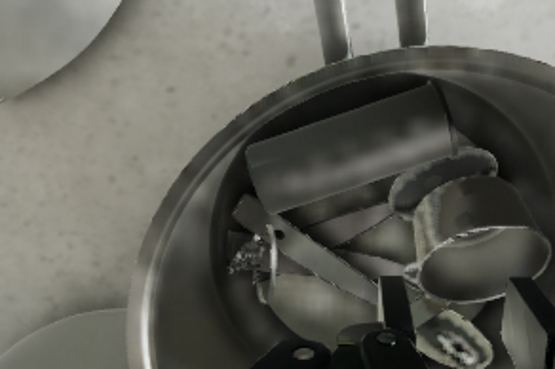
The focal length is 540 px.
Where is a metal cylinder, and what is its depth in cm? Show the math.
Location: (392, 149)
Edge pixels: (254, 187), (450, 115)
Span in the image = sqrt((450 - 254)**2 + (187 - 115)**2) = 209 px
True span ~ 8.1 cm
Depth = focal length * true span / span in the image = 540 * 8.1 / 209 = 20.9 cm
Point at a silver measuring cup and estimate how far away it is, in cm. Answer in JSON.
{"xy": [506, 242], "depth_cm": 24.6}
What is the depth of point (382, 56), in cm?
13.4
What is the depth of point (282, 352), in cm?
11.6
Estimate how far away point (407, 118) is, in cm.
21.1
